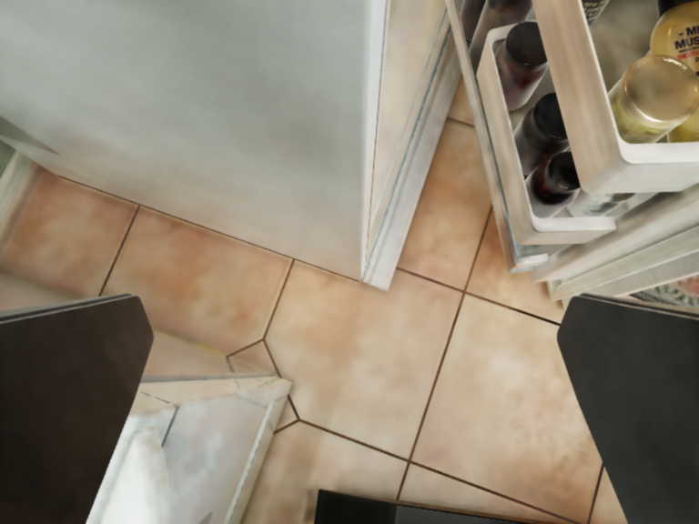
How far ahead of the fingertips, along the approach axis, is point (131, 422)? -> 87 mm
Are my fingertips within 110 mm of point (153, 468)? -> nope
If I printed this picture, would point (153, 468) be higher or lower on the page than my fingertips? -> lower
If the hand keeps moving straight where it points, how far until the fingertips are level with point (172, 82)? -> 353 mm
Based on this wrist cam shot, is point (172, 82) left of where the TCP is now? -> yep
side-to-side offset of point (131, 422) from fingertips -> left: 114 mm
